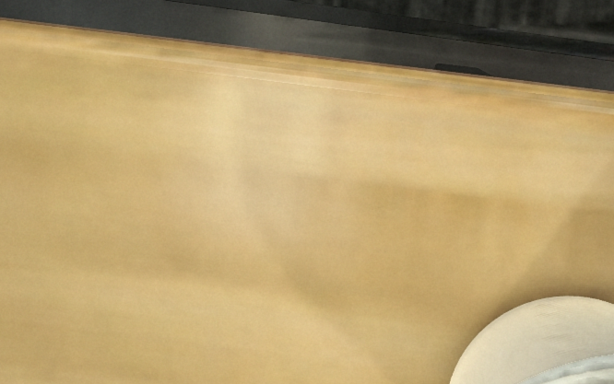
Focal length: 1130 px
Query: Which one is closer to the lens, pixel (x=408, y=347) or pixel (x=353, y=0), in this image?
Result: pixel (x=408, y=347)
Query: Given 49 centimeters, is pixel (x=96, y=235) nearer the camera than that? (yes/no)
Result: yes
Query: I'd like the distance from the camera to pixel (x=27, y=131). No need to be exact.
Result: around 26 centimeters
Query: What depth does the camera see pixel (x=93, y=13) at? No need to be exact.
Result: around 126 centimeters
Query: Work out whether pixel (x=407, y=59) or pixel (x=236, y=219) is the more distant one.
Result: pixel (x=407, y=59)
Query: Work out how far pixel (x=96, y=235) is from pixel (x=408, y=347). No need to be exact.
Result: around 8 centimeters
